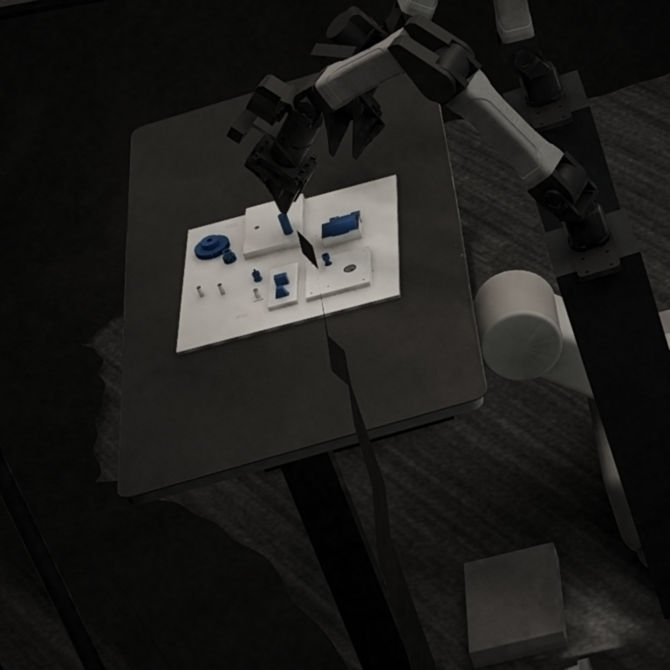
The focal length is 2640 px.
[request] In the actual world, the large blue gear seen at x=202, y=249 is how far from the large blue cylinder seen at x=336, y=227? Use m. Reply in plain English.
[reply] The estimated distance from the large blue cylinder seen at x=336, y=227 to the large blue gear seen at x=202, y=249 is 0.26 m.
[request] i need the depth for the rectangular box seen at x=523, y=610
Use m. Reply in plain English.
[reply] The camera sees the rectangular box seen at x=523, y=610 at a depth of 4.68 m.
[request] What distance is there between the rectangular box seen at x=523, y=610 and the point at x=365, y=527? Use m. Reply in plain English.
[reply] Straight-line distance, the rectangular box seen at x=523, y=610 to the point at x=365, y=527: 0.50 m.
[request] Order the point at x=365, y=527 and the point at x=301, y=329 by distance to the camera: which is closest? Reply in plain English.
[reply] Weighing the point at x=365, y=527 against the point at x=301, y=329 for camera distance, the nearer is the point at x=301, y=329.
